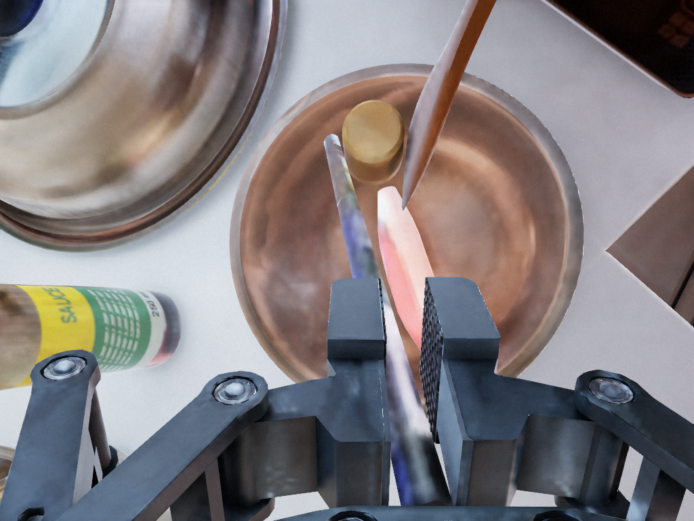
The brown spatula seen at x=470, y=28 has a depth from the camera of 20.1 cm.
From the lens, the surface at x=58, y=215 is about 45.5 cm away.
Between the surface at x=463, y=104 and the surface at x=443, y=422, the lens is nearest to the surface at x=443, y=422.
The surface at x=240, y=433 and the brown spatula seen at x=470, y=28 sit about 17.8 cm from each other.
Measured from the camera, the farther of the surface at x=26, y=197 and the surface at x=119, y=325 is the surface at x=26, y=197.
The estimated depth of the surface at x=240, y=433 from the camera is 6.3 cm.
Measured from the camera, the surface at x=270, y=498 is 7.2 cm away.
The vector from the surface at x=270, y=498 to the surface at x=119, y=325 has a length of 33.1 cm.
